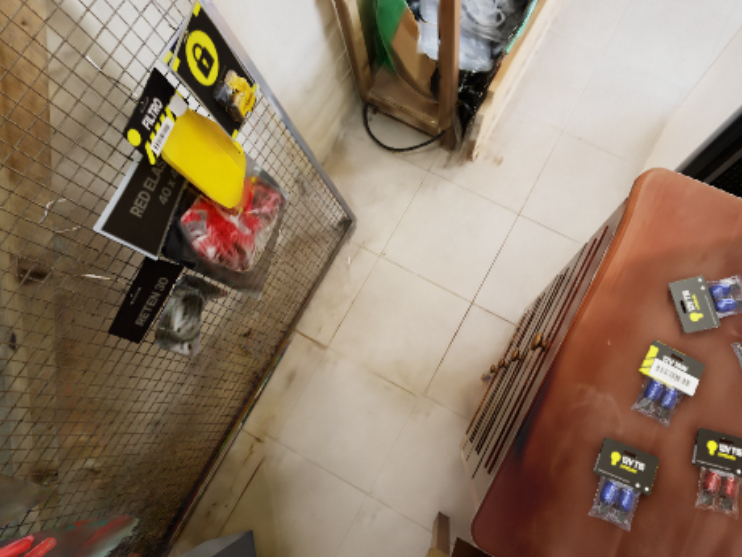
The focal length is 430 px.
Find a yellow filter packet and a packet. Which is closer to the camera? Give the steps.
Yellow filter packet: at (181, 126), depth ≈ 69.5 cm
Packet: at (713, 481), depth ≈ 43.3 cm
Compare the depths: 43.3 < 69.5
Answer: packet
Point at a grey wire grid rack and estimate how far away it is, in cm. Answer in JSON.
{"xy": [157, 551], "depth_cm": 119.7}
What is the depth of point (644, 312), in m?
0.483
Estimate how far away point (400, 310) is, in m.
1.365
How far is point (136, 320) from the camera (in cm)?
77.2
